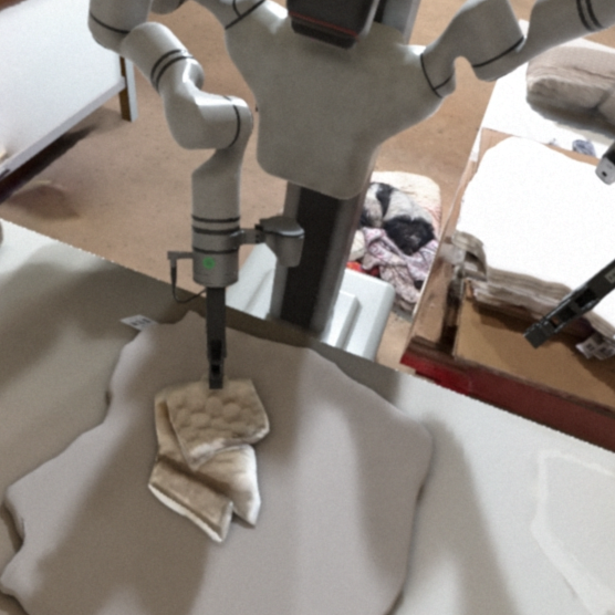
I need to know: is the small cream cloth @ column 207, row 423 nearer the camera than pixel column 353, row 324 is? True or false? True.
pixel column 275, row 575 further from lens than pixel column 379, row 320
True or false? False.
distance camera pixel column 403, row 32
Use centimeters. 94.0 cm.
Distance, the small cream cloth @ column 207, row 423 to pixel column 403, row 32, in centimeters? 71.9 cm.
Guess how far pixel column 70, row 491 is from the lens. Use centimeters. 67.6 cm.
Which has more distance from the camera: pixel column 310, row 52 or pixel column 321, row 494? Pixel column 310, row 52.
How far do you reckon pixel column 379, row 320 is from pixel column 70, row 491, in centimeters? 115.9 cm.
